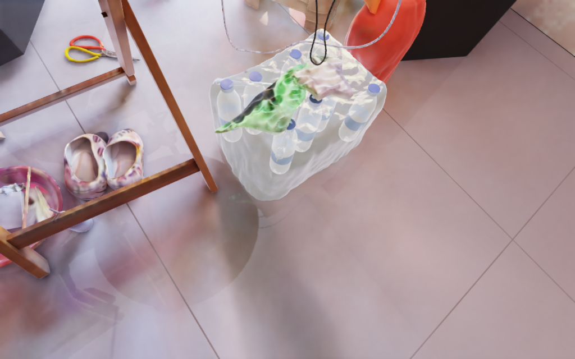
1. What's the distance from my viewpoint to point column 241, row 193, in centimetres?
approximately 69.8 centimeters
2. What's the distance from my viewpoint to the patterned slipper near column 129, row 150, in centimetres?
approximately 70.0 centimeters
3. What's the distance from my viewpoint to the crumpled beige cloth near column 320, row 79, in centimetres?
approximately 57.1 centimeters
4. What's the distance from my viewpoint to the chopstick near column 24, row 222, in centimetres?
approximately 57.6 centimeters
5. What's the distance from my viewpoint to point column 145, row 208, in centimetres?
approximately 65.4 centimeters
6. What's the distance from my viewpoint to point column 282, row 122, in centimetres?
approximately 52.0 centimeters
